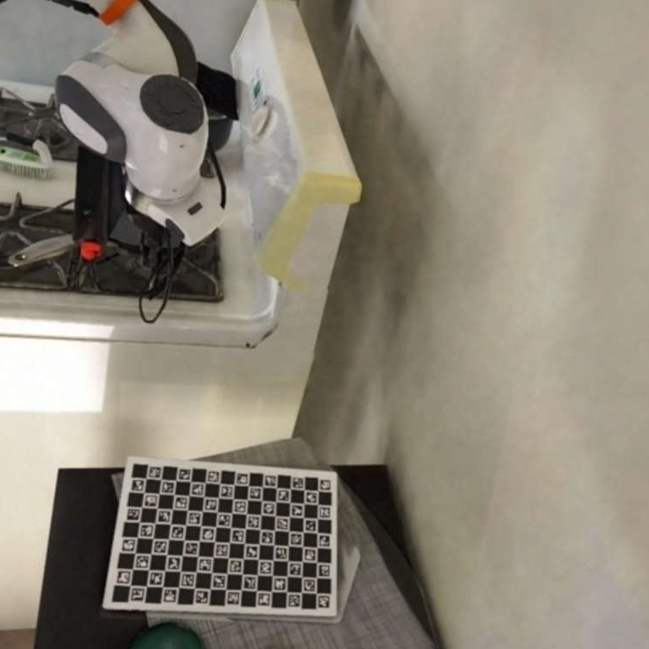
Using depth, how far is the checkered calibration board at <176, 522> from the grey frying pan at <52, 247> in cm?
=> 40.3 centimetres
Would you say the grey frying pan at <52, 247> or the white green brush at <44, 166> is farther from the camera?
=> the white green brush
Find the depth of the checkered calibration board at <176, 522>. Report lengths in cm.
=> 95.2 centimetres
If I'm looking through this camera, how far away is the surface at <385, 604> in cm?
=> 96.6 centimetres
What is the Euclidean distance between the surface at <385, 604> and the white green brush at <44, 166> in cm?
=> 93.8 centimetres
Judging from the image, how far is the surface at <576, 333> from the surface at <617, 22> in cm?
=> 29.5 centimetres
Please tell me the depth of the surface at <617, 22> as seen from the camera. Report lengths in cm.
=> 65.3 centimetres
